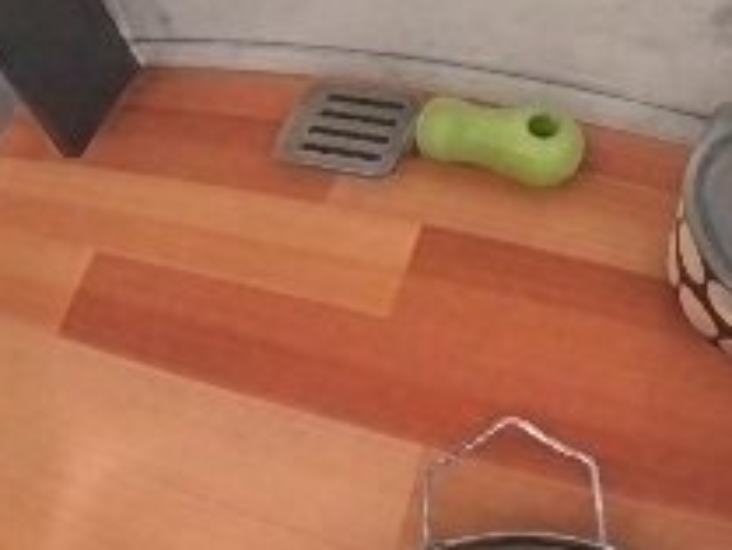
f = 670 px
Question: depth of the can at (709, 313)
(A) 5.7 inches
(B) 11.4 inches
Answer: A

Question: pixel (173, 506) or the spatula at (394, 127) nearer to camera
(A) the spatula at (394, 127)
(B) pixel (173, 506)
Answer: B

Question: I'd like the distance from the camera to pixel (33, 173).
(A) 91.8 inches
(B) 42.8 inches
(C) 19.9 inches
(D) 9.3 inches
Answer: D

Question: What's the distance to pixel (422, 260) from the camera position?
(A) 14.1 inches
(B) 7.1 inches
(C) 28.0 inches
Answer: B

